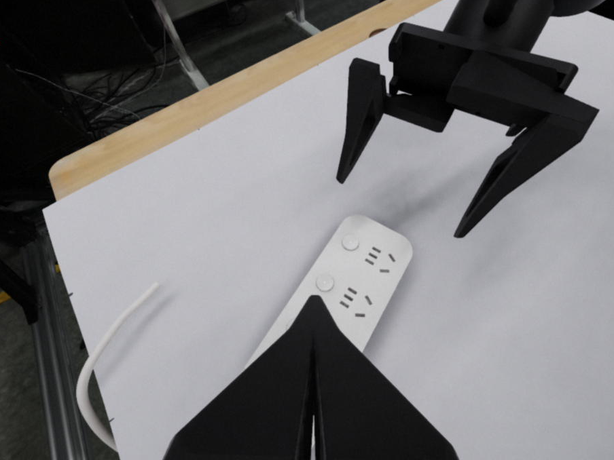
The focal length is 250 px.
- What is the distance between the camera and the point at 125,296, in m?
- 0.246 m
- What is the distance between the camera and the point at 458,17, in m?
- 0.161 m
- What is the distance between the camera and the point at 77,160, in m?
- 0.359 m
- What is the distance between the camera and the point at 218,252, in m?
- 0.260 m
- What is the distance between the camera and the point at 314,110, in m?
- 0.342 m
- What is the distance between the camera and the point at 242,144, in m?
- 0.323 m
